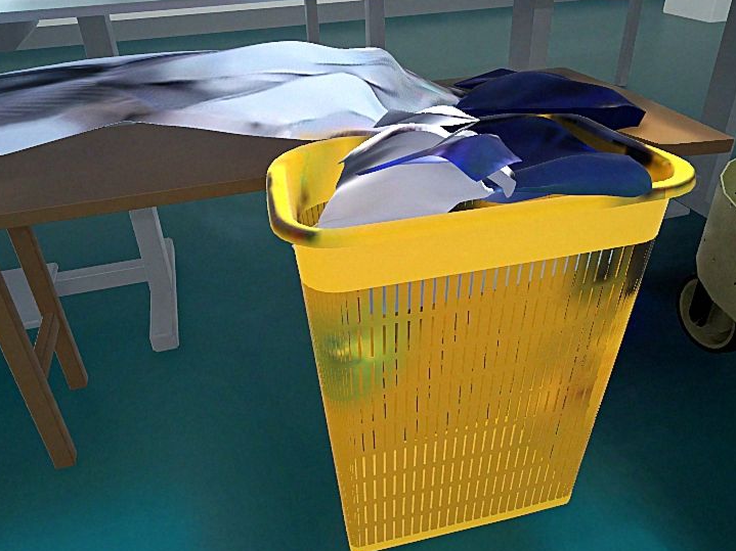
### Which would the camera see as farther away: the spot at (55, 67) or the spot at (201, 117)?
the spot at (55, 67)

### What is the range offset of the spot at (389, 520) behind the grey cloth located at (54, 106)? Answer in cm.
14.4 centimeters

### Measure how much further back the spot at (484, 132) is relative to the spot at (402, 358). Answer in cm.
11.8 centimeters

### The yellow plastic basket located at (398, 483) is how far from the camera? Answer in cm.
76.5 centimeters

### Range to the spot at (692, 123)? Answer in cm.
81.2 centimeters

